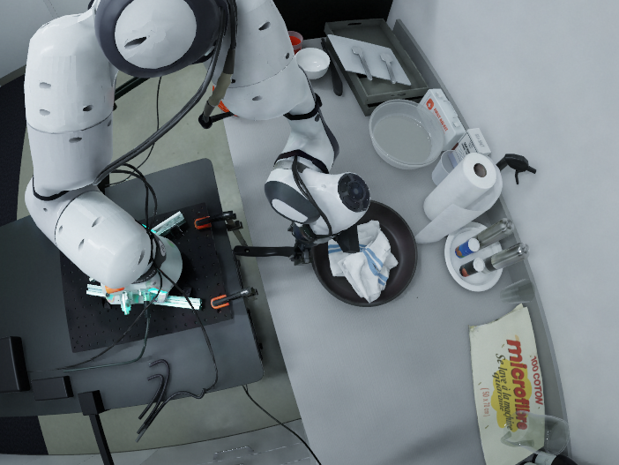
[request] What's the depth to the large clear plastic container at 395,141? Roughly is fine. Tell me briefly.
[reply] 111 cm.
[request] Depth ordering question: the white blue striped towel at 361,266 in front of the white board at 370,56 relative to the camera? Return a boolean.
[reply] True
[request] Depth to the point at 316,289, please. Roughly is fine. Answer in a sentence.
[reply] I'd estimate 96 cm.
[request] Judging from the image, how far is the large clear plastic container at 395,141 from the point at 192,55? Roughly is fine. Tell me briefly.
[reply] Around 95 cm.
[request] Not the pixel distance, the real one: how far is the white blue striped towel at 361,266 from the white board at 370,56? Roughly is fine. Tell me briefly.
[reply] Best guess: 76 cm.
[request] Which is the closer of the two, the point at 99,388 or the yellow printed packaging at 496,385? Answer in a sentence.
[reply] The point at 99,388 is nearer.
